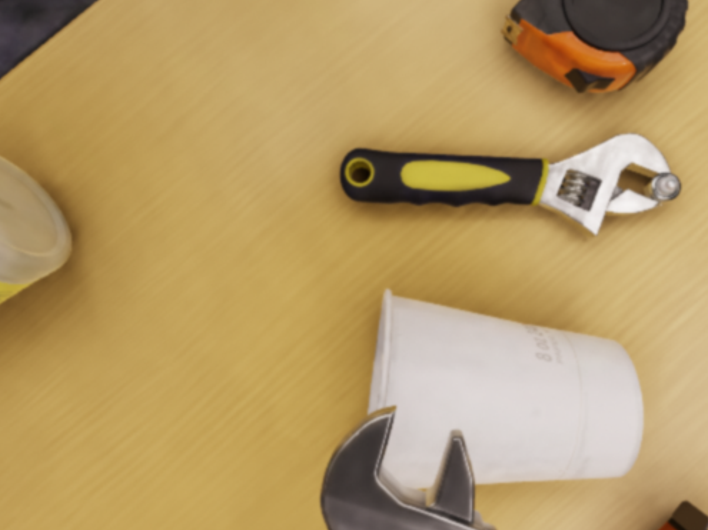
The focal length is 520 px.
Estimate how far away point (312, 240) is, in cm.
27.6
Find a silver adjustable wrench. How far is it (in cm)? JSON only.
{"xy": [372, 503], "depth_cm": 12.4}
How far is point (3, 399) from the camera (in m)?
0.271
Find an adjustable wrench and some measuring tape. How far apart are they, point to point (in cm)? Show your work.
Adjustable wrench: pixel (428, 186), depth ≈ 25.7 cm
Measuring tape: pixel (638, 13), depth ≈ 24.4 cm
Difference across the image ≈ 12.8 cm
Depth difference = 25.7 − 24.4 = 1.3 cm
Straight-line distance = √(difference across the image² + depth difference²) = √(12.8² + 1.3²) = 12.9 cm
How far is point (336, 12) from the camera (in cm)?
28.5
